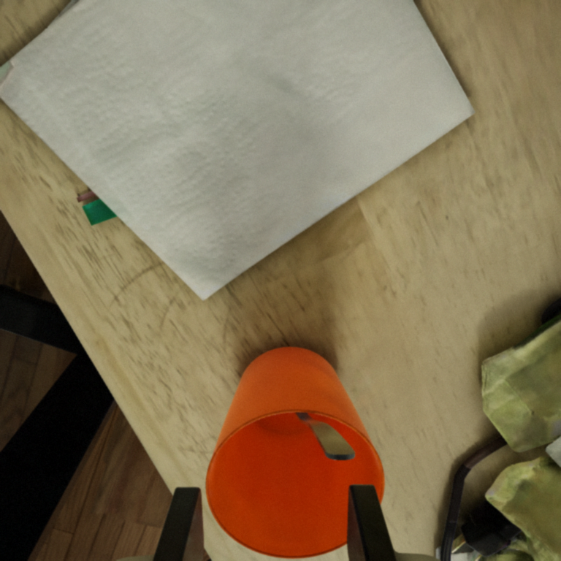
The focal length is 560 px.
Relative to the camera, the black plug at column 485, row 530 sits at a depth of 32.8 cm.
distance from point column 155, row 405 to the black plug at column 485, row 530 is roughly 20.6 cm
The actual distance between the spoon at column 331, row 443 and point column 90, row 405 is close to 95.9 cm.
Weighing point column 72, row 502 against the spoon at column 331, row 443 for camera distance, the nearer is the spoon at column 331, row 443.
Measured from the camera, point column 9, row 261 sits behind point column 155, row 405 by 92.9 cm.
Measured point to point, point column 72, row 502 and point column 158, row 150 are 143.0 cm apart.
